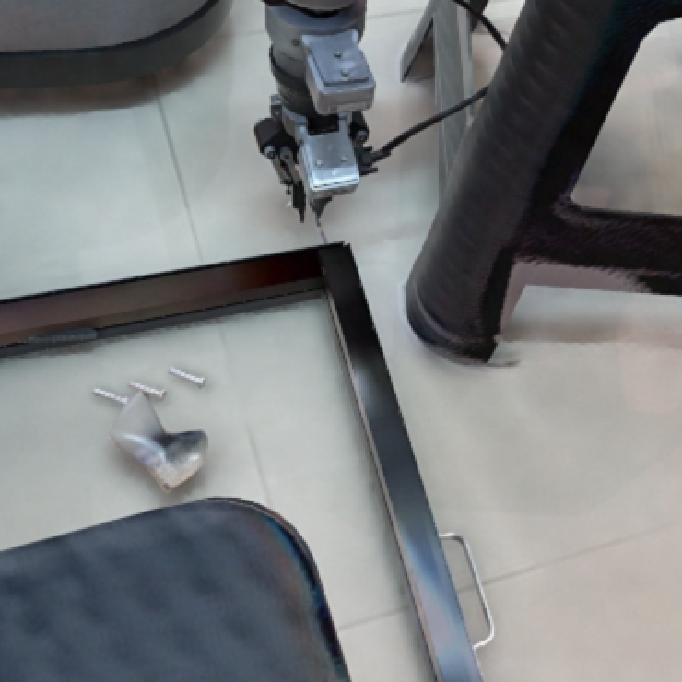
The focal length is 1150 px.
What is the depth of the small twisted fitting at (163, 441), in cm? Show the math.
Actual size ≈ 7.5 cm
Edge pixels: (125, 405), (195, 471)
Apparent size = √((195 - 125)² + (471 - 405)²) = 96 px
Depth = focal length × actual size / apparent size = 1150 × 7.5 / 96 = 89.8 cm
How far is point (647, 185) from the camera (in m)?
1.166
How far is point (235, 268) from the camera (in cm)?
96.7
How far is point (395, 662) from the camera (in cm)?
85.4
